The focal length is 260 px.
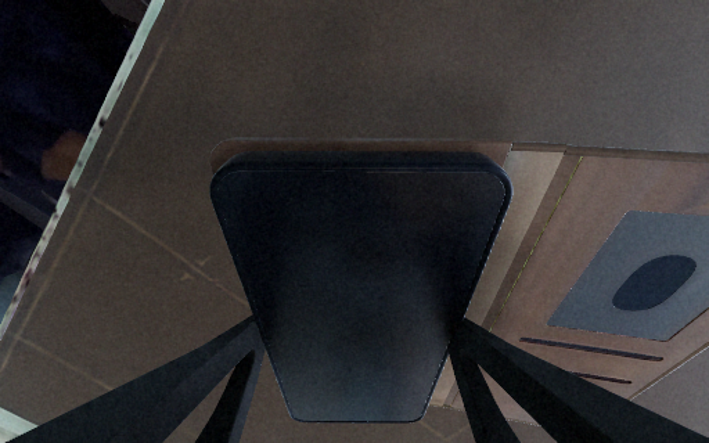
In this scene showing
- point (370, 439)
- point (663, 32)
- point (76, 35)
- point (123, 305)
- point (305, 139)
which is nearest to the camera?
point (305, 139)

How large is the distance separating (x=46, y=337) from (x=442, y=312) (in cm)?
52.2

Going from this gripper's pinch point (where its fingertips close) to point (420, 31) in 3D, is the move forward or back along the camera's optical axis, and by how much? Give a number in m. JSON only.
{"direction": "forward", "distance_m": 0.111}

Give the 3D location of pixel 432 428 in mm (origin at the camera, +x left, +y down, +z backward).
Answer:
(-111, 294, -369)

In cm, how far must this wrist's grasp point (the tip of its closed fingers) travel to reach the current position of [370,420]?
8.7

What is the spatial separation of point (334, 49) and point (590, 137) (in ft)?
0.83

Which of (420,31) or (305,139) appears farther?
(420,31)

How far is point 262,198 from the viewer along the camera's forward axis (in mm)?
68

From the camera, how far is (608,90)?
0.762 feet

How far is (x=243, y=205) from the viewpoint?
0.226 feet

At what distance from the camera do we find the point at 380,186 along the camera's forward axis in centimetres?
6.6

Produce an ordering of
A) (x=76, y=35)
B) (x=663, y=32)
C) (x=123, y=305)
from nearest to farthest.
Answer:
(x=663, y=32) → (x=123, y=305) → (x=76, y=35)

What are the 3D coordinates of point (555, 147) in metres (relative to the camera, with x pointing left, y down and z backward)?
(-0.053, -0.020, -0.069)

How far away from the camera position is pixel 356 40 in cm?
22.8

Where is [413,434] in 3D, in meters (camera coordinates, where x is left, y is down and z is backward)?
(-0.085, 0.305, -0.373)

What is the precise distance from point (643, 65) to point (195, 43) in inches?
15.52

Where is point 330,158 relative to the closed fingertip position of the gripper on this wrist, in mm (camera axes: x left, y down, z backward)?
(7, -60, 49)

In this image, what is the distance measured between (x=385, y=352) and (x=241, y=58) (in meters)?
0.27

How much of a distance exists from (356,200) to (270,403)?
1.360ft

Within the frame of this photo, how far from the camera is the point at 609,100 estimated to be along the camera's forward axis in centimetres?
23.5

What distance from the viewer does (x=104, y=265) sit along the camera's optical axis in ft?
1.01

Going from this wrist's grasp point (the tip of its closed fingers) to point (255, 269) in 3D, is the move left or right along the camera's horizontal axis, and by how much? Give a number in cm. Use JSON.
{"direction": "left", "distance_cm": 3.2}

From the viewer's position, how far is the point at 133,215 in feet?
0.94

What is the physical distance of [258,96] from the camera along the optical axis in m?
0.24

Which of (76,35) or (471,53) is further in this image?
(76,35)

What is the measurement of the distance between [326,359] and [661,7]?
0.37m

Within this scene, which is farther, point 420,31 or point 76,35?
point 76,35
